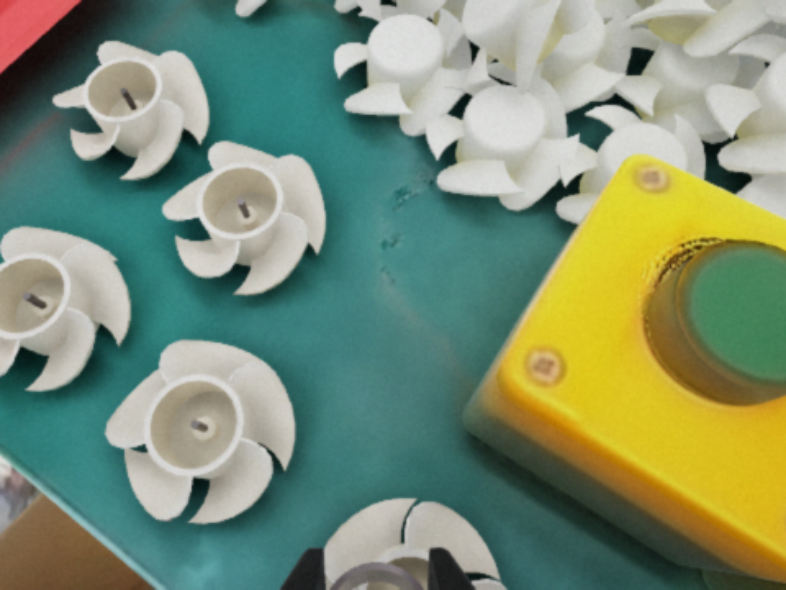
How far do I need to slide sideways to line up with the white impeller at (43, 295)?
Left by 9.7 cm

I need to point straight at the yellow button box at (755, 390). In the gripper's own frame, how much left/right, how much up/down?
Right by 6.4 cm and up by 3.4 cm

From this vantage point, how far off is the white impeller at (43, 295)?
16.7 cm

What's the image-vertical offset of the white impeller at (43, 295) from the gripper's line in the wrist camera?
Up by 2.5 cm

